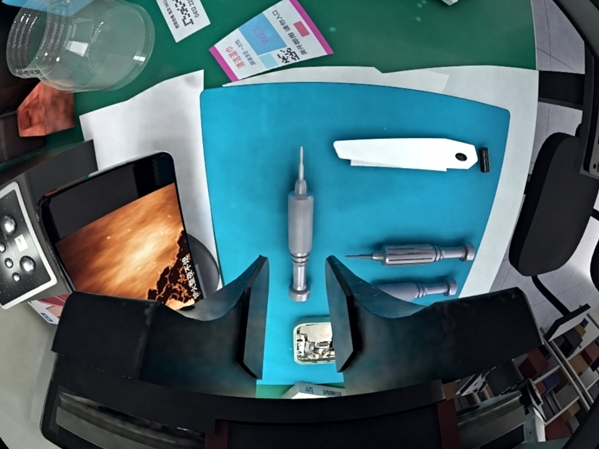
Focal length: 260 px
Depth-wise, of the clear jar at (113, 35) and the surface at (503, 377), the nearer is the clear jar at (113, 35).
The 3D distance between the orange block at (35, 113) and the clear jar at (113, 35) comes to 10.7 cm.
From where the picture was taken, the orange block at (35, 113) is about 10.3 cm away.
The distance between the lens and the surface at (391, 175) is 16.3 cm.
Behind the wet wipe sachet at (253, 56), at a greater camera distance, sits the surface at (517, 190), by 4.6 cm.
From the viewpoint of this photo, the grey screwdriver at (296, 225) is 16.0 cm away.
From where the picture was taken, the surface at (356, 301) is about 8.0 cm away.
